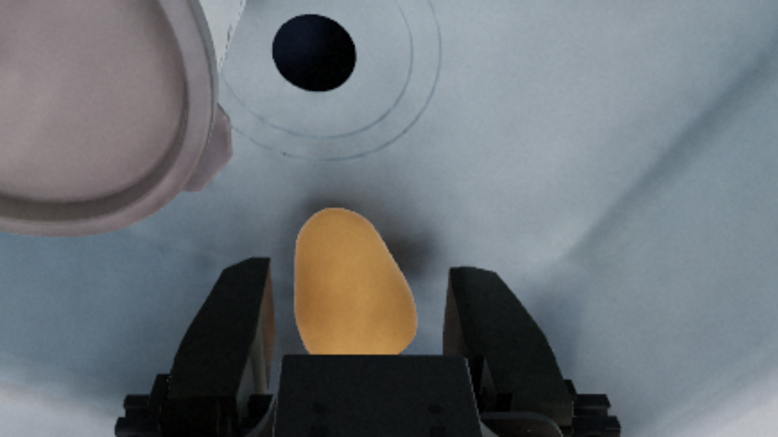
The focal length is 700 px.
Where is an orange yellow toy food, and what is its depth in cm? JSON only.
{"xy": [359, 316], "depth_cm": 17.2}
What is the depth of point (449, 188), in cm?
17.9
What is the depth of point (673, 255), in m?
0.163
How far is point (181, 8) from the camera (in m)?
0.087
